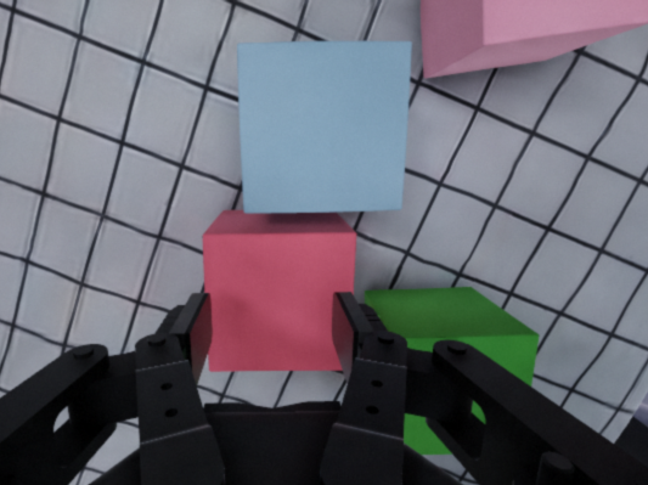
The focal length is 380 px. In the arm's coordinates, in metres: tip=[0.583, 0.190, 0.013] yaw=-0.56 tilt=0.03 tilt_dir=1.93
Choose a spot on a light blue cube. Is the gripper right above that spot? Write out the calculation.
Light blue cube: pixel (303, 97)
Where the gripper would land: (273, 293)
Gap right in the image ~ 0.014 m
Gap up in the image ~ 0.088 m
Image right, in the arm's axes = (cos(yaw), sin(yaw)) = (cos(-0.56), sin(-0.56)) = (0.847, -0.531)
Image up, in the arm's axes = (-sin(yaw), cos(yaw)) = (0.531, 0.847)
Move = gap right * image right + gap up * image up = 0.014 * (0.847, -0.531) + 0.088 * (0.531, 0.847) = (0.059, 0.067) m
Goal = tip + move = (0.583, 0.190) + (0.059, 0.067) = (0.642, 0.257) m
Length of the move = sqrt(0.059**2 + 0.067**2) = 0.089 m
Lined up (within 0.02 m)? 0.089 >= 0.02, so no
